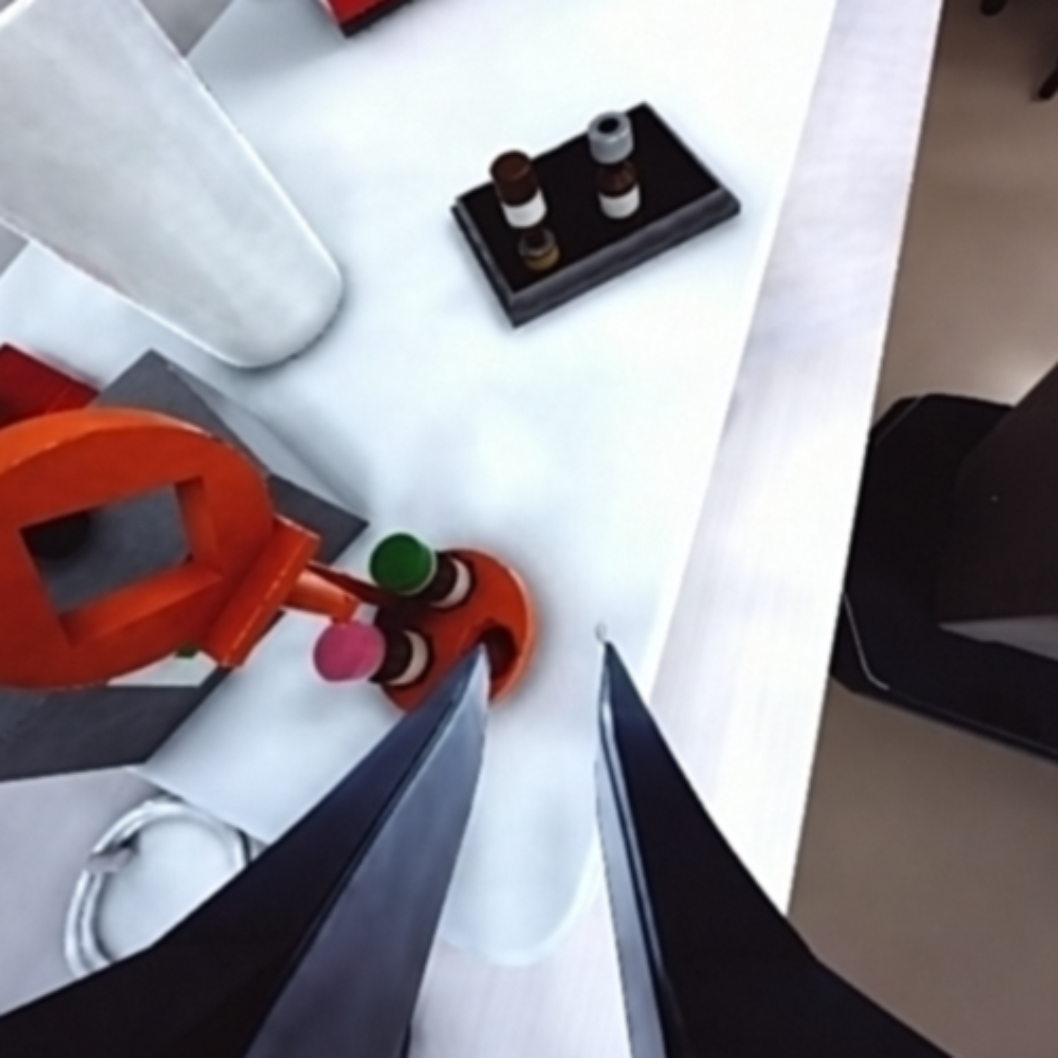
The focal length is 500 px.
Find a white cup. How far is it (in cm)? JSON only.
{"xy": [75, 149], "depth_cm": 14.4}
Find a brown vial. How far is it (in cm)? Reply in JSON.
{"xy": [523, 210], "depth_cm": 19.2}
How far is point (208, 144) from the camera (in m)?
0.171
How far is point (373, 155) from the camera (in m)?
0.283
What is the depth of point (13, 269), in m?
0.304
